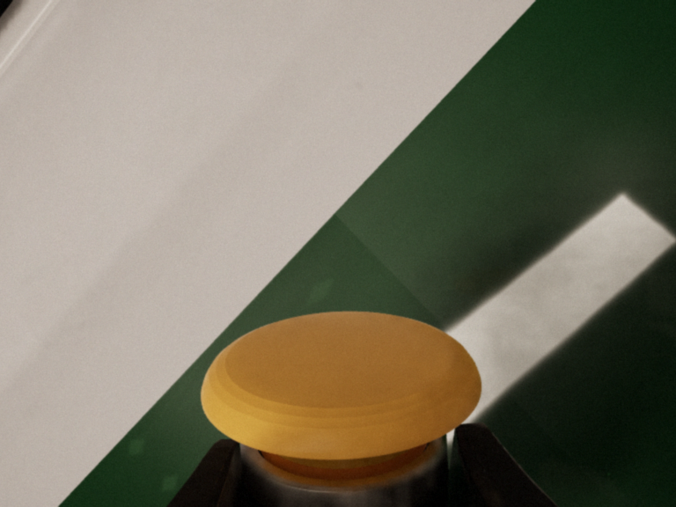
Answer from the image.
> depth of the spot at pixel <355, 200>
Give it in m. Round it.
0.21 m
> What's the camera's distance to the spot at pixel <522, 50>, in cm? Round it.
20 cm
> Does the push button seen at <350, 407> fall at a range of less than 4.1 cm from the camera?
No
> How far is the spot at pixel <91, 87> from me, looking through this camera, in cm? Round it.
32 cm
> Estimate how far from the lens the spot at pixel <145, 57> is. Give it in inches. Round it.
12 in
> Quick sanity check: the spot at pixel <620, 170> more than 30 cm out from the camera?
No
